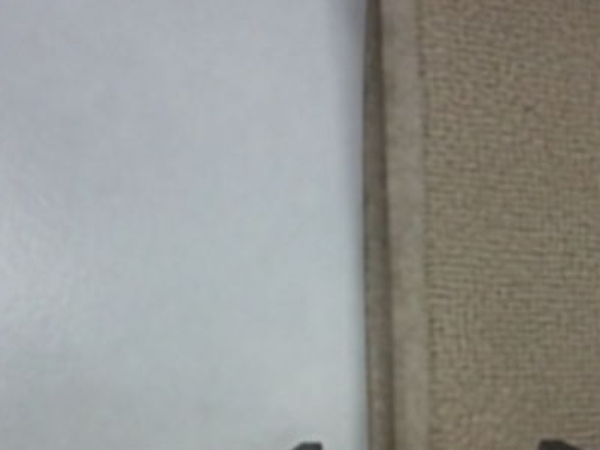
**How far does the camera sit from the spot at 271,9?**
15.6 cm.

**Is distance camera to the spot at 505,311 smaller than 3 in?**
No.

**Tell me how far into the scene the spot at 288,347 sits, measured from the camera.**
14.2 cm.

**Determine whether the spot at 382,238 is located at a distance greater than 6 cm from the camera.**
Yes.

